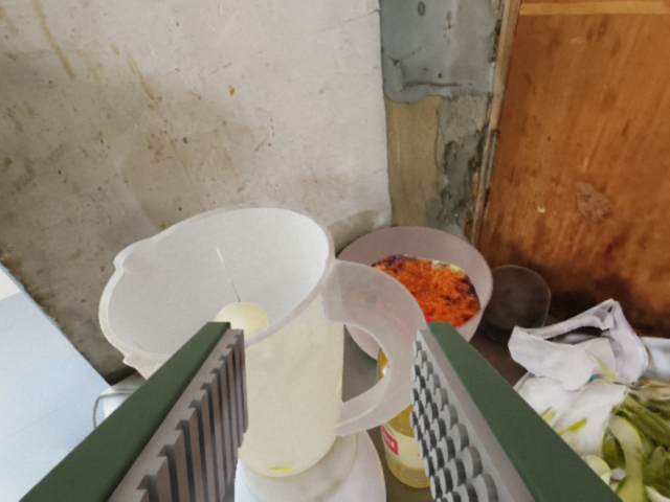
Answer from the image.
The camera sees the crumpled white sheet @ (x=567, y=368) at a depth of 428 mm.
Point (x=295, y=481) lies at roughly 311 mm from the camera.
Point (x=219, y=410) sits 59 mm from the camera.
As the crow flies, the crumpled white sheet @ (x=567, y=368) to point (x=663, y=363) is 137 mm.
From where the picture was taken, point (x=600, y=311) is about 466 mm away.
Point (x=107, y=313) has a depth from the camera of 210 mm.
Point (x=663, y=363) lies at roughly 453 mm from the camera.
